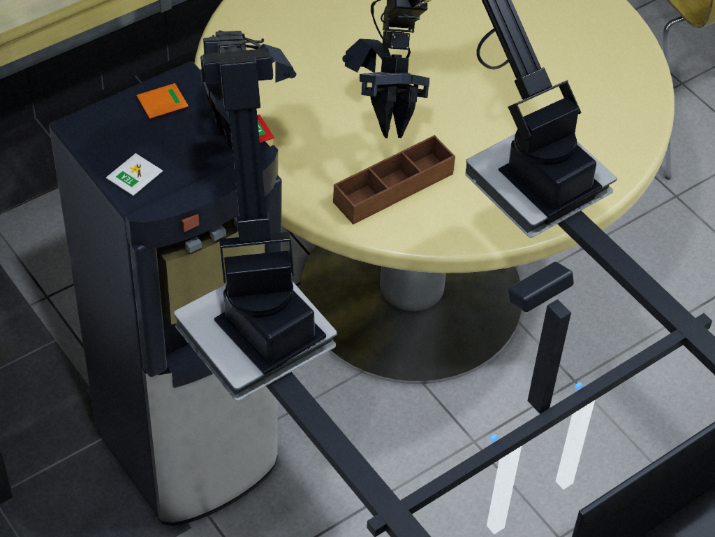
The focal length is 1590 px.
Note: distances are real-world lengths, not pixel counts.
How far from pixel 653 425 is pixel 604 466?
0.17 meters

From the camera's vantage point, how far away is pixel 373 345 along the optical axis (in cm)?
374.7

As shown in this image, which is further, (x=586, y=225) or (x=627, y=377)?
(x=586, y=225)

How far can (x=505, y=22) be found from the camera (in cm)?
261.3

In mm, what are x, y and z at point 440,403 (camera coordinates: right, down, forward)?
(192, 311, 3673)

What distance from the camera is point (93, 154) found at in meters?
2.78

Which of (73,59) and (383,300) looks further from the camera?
(73,59)

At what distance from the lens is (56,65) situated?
4.11 meters

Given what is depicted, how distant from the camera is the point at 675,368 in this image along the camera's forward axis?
3.76 m

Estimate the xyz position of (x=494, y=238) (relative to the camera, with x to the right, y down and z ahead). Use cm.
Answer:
(25.9, -5.6, 302.8)

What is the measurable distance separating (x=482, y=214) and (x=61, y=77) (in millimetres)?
1530

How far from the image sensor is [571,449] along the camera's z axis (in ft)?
8.50

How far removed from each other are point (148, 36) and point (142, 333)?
1528mm

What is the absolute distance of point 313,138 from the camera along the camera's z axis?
3.18 m

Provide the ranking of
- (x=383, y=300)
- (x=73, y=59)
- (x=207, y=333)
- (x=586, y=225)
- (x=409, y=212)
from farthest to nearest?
(x=73, y=59) → (x=383, y=300) → (x=409, y=212) → (x=586, y=225) → (x=207, y=333)

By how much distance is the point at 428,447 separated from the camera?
3594mm

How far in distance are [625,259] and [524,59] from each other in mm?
373
